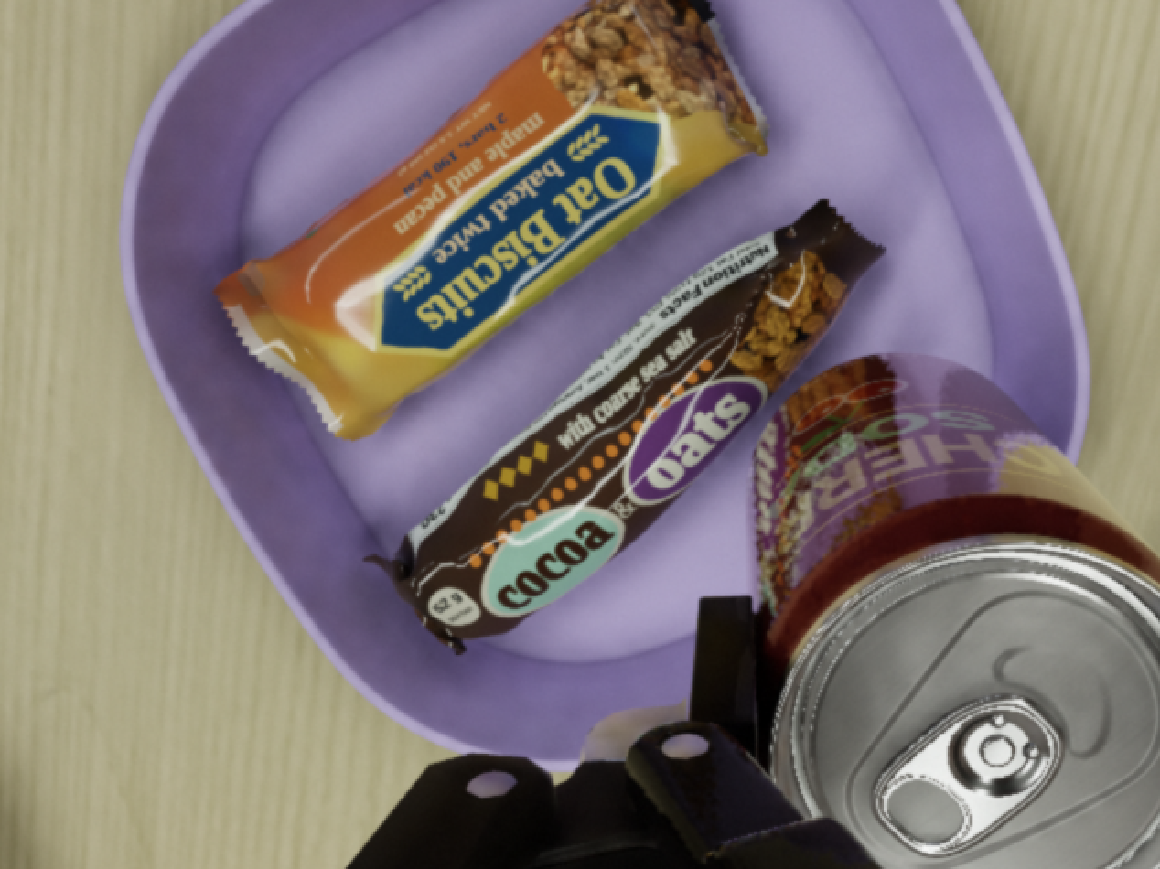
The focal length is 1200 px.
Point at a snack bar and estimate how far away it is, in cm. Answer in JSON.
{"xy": [723, 370], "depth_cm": 24.5}
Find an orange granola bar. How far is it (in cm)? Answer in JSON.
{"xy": [403, 273], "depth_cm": 25.0}
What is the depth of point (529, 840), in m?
0.108
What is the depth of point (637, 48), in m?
0.242
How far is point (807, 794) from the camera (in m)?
0.147
